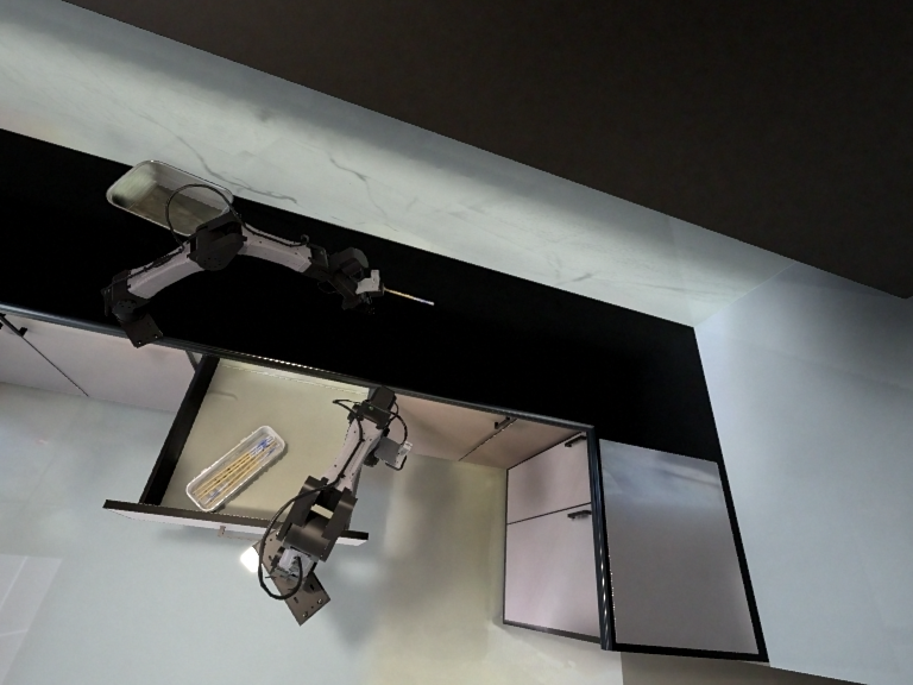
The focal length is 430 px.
Q1. Test: the white plastic holder near (243, 446) width greater than 0.43 ft? (yes/no)
A1. no

Q2. What depth does the camera see the white plastic holder near (243, 446) at? Roughly is fine.
A2. 4 ft

